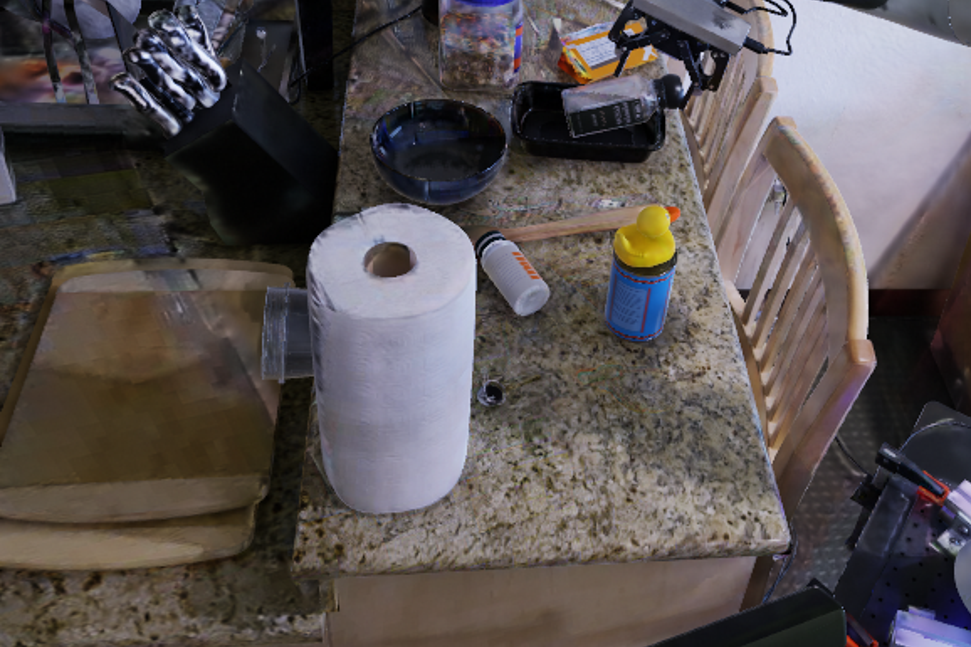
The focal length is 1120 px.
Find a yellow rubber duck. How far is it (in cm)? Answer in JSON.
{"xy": [645, 242], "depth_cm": 126.8}
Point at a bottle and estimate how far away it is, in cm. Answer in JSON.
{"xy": [640, 98], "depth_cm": 159.5}
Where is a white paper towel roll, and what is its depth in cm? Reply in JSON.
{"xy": [363, 310], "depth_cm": 94.9}
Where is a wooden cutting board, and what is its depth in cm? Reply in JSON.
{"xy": [152, 439], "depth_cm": 124.5}
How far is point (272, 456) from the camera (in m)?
1.257
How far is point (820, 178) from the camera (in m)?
1.503
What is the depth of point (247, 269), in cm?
148.5
